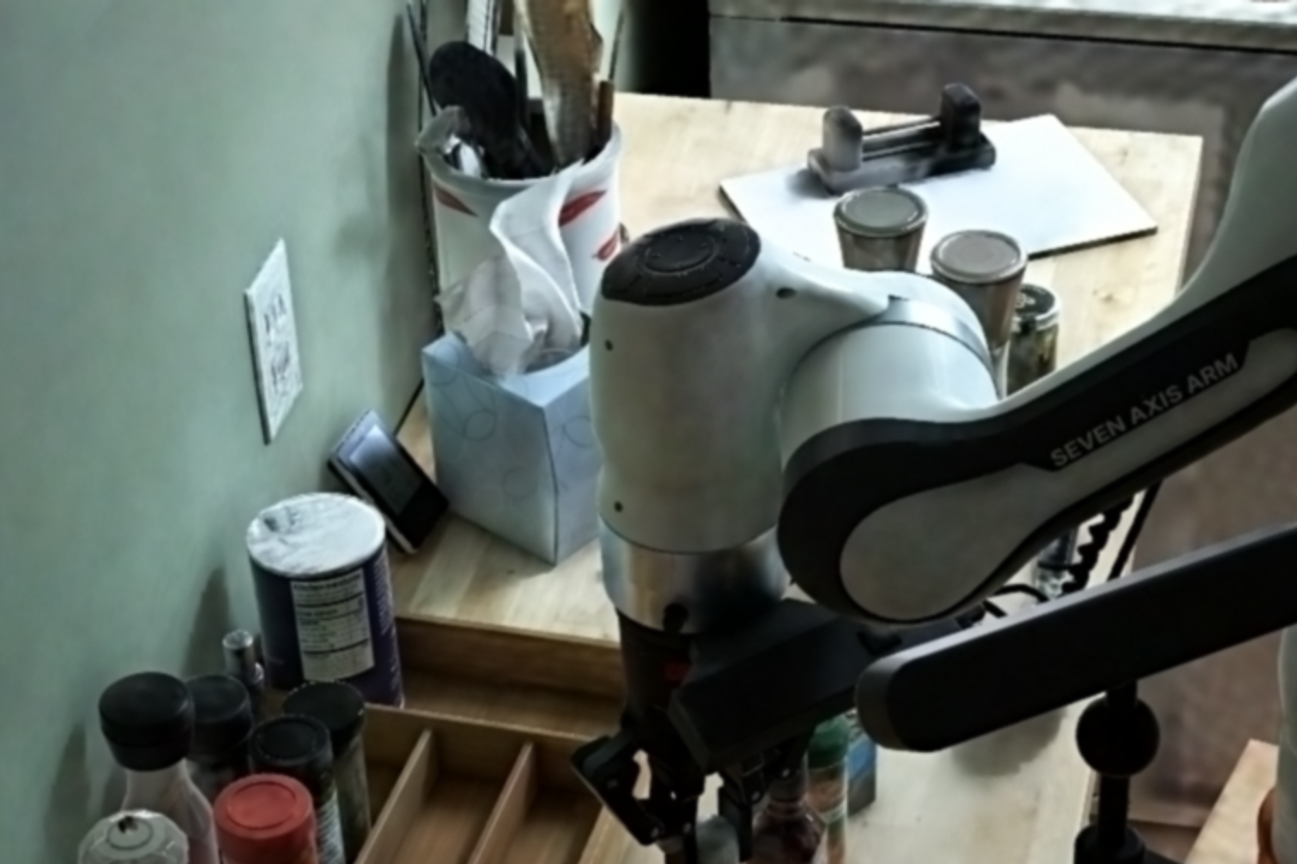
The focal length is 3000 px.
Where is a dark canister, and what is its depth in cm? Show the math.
Pixel: (316, 595)
Endpoints: (258, 611), (391, 596)
Size in pixels = √((391 − 258)² + (611 − 596)²) = 134 px
Real size ≈ 8.2 cm
Distance = focal length × real size / size in pixels = 3000 × 8.2 / 134 = 183.6 cm
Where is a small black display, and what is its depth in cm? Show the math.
Pixel: (358, 459)
Endpoints: (345, 433), (429, 533)
Size in pixels = √((429 − 345)² + (533 − 433)²) = 131 px
Real size ≈ 9.0 cm
Distance = focal length × real size / size in pixels = 3000 × 9.0 / 131 = 206.1 cm
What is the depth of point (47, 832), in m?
1.630
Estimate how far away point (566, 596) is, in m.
2.004
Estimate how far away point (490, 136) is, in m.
2.087
